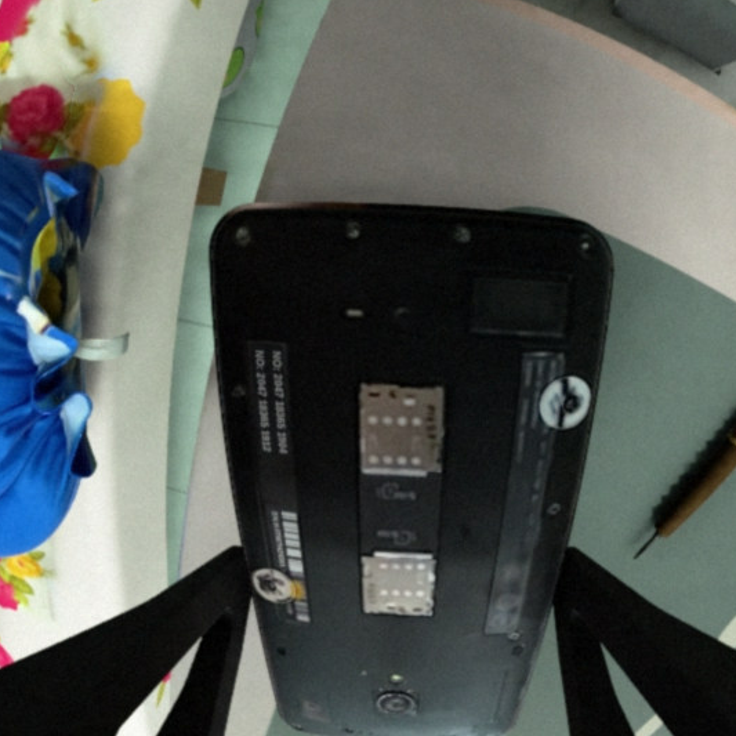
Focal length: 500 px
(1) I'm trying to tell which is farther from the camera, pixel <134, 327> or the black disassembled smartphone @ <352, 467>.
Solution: pixel <134, 327>
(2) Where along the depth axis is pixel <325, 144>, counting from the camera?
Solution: 117 mm
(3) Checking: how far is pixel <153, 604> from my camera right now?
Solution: 74 mm
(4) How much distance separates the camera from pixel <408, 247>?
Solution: 78 mm
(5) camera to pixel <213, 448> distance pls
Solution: 144 mm
